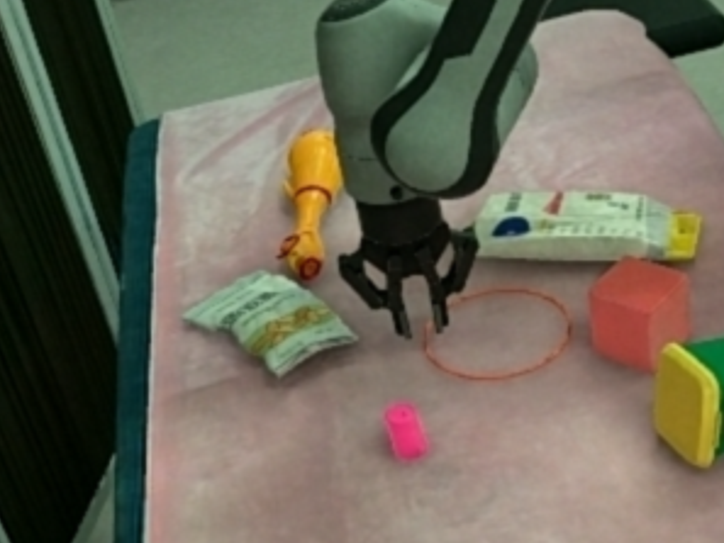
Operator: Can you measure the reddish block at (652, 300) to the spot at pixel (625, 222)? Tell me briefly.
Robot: Roughly 0.22 metres in a straight line.
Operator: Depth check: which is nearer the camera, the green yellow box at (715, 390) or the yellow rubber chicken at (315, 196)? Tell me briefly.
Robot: The green yellow box, by the look of it.
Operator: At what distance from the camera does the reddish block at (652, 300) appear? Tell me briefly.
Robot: The depth is 1.20 metres.
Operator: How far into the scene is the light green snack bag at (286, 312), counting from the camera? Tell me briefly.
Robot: Approximately 1.36 metres.
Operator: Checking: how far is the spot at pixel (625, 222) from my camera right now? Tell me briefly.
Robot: Somewhere near 1.40 metres.
